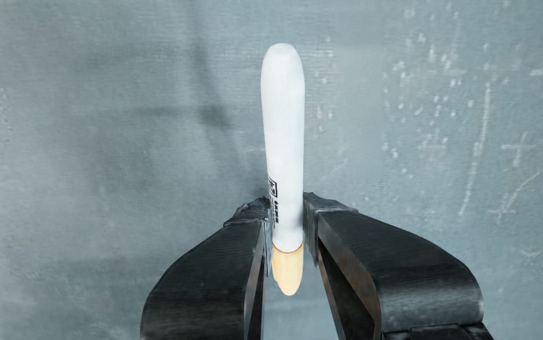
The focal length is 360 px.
The z-distance from the camera to the spot at <393, 57> is 17.0 centimeters.
Comparing how far the spot at <40, 316> and the white pen at <281, 135> are from the camera, the farther is the spot at <40, 316>.
The estimated distance from the spot at <393, 57> to the spot at <432, 305> is 13.2 centimeters.
Seen from the camera, the spot at <207, 31> lies at a depth of 15.9 centimeters.
The spot at <450, 1> appears at a camera distance of 16.1 centimeters.
Measured from the camera, the spot at <432, 305> is 6.7 centimeters away.
